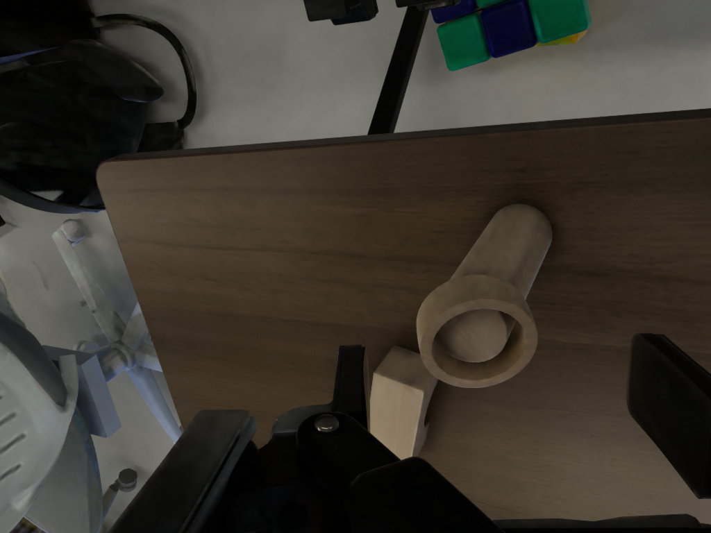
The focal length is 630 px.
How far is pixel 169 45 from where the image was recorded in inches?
47.12

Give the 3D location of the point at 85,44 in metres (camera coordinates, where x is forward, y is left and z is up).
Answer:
(1.183, 0.507, 0.416)

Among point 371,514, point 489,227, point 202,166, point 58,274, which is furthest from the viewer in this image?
point 58,274

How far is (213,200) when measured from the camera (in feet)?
1.222

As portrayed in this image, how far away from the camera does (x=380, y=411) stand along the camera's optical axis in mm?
347

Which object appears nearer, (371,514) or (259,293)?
(371,514)

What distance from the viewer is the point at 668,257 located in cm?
27.4

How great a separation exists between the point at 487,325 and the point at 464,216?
9.7cm

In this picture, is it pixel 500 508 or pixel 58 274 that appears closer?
pixel 500 508

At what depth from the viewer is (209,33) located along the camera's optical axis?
1147mm

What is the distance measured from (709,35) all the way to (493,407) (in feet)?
2.342

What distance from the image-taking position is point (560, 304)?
305mm

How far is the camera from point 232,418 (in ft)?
0.359

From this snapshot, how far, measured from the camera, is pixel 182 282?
1.361 feet

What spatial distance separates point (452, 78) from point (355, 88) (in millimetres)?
172

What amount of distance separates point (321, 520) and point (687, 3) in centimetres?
91.0

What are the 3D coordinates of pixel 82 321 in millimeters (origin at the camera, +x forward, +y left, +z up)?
(1719, 743, -150)

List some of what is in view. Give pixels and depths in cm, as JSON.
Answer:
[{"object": "wooden ring", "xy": [468, 295], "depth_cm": 21.0}]
